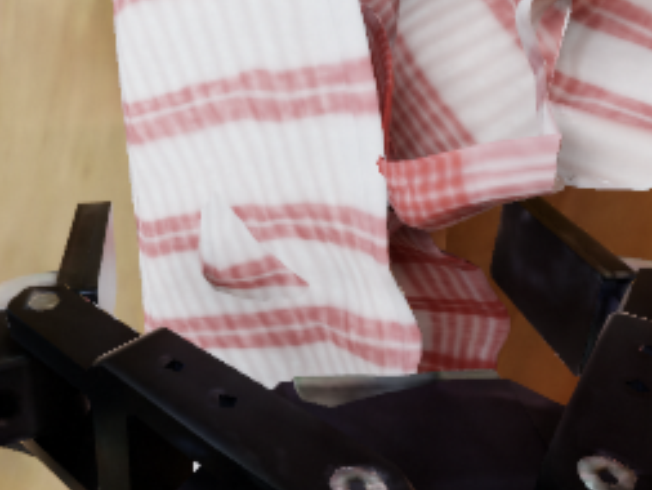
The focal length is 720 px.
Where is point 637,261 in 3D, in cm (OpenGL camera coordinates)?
(5.6, -0.3, -14.6)

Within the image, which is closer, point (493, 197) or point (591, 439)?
point (591, 439)

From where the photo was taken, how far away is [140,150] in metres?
0.165

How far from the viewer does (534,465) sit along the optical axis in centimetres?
9.0

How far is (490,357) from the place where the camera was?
195mm

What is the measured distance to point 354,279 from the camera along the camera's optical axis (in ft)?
0.523

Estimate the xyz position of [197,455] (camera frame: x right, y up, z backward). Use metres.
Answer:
(-0.015, -0.024, -0.081)

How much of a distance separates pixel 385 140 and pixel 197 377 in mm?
65

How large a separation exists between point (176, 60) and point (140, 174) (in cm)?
3.2

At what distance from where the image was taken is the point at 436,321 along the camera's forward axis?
191 mm

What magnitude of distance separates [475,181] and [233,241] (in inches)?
2.31

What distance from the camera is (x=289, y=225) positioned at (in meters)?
0.158

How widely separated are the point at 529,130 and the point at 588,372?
0.213ft

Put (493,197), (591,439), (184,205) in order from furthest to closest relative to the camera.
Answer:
(184,205) > (493,197) > (591,439)

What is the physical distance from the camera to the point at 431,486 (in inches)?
3.35

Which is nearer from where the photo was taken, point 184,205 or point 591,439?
point 591,439

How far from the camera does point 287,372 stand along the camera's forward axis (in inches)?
7.23

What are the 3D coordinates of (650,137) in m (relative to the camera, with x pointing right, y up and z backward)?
(0.052, 0.018, -0.129)

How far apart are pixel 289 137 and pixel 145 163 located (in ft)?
0.136

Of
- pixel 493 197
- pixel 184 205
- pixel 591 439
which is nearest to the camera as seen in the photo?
pixel 591 439

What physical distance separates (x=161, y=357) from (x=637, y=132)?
8.9 cm

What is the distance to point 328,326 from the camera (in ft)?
0.556
